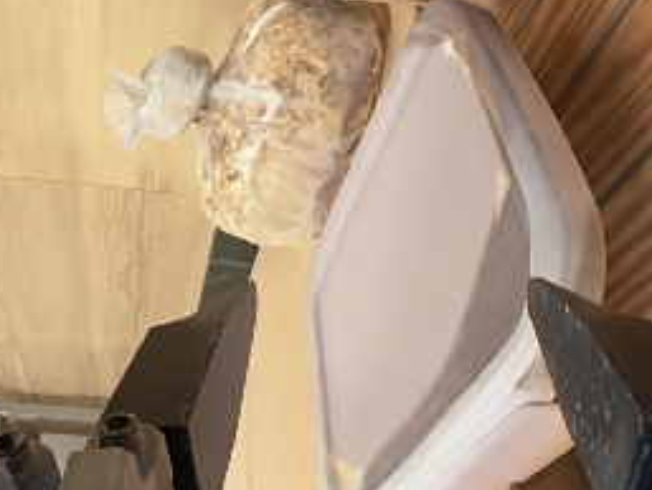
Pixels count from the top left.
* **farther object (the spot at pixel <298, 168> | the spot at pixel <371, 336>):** The spot at pixel <298, 168>
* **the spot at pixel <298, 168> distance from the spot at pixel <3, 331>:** 97cm
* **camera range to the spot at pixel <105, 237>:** 94cm
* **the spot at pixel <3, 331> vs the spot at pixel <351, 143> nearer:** The spot at pixel <351, 143>
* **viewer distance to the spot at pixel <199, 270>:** 103cm
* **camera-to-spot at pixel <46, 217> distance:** 89cm
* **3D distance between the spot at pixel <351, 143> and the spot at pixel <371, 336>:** 18cm
